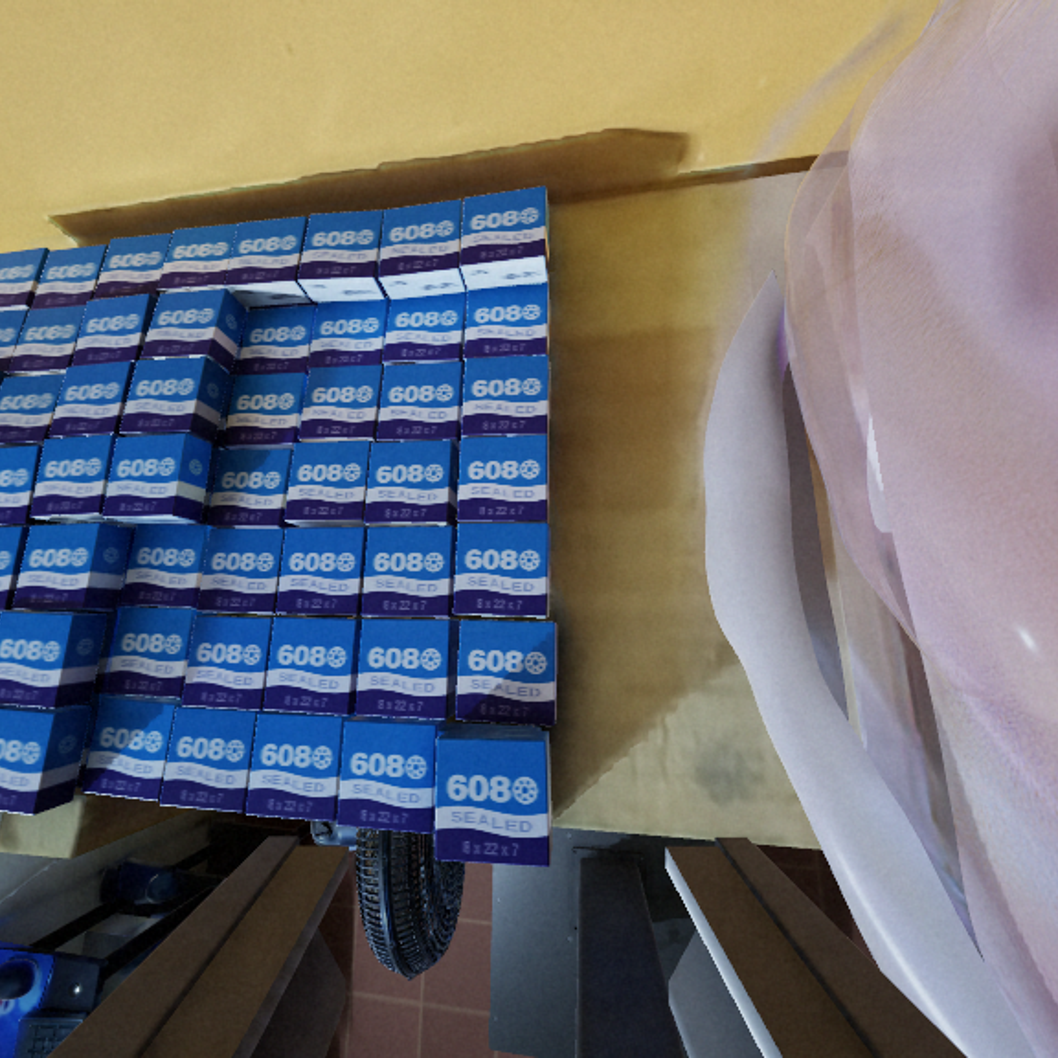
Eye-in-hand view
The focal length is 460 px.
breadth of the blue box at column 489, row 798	37 mm
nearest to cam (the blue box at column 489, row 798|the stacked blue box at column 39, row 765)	the blue box
